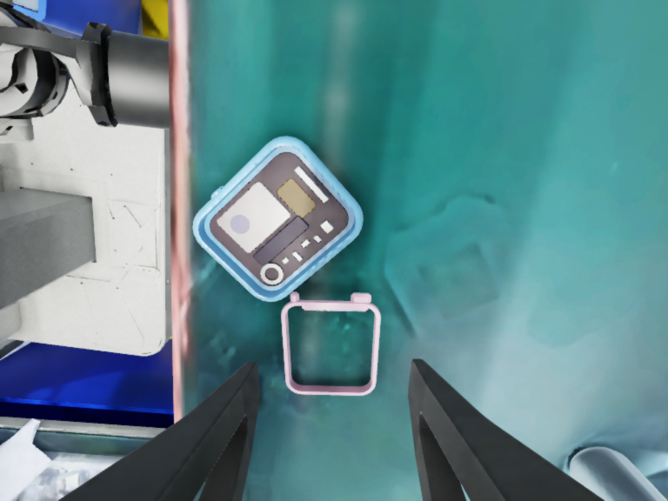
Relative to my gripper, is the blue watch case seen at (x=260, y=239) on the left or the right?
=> Left for the blue watch case seen at (x=260, y=239).
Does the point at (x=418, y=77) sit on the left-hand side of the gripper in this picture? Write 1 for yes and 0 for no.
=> 0
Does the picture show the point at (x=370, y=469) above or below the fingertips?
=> The point at (x=370, y=469) appears below the fingertips in the picture.
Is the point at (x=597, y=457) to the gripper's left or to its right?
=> Easy: right.
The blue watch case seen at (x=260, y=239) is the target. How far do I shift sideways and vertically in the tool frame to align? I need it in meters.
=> You'd move 0.024 meters left and 0.034 meters up.
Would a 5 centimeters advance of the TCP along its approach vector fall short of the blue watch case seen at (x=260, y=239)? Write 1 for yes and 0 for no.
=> 0
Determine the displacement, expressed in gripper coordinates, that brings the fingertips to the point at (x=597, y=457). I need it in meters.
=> Go 0.104 meters right, 0.055 meters down and 0.015 meters forward.
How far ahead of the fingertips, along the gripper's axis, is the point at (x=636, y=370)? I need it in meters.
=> 0.026 meters or so.
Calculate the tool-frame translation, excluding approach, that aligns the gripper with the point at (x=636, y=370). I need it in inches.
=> To line the gripper up with the point at (x=636, y=370) in its own frame, it should move 4.5 inches right and 0.8 inches down.
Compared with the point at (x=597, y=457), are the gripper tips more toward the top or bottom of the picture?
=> The gripper tips are closer to the top edge than the point at (x=597, y=457).
